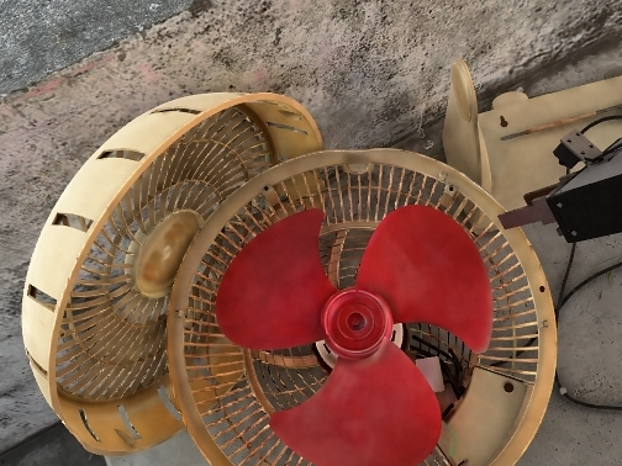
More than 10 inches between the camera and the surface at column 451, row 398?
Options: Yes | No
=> Yes
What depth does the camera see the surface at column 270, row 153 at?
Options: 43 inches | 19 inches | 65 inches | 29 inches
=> 29 inches
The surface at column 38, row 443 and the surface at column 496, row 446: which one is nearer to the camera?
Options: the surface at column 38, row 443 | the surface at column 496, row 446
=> the surface at column 496, row 446
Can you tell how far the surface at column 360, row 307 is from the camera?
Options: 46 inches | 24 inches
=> 24 inches
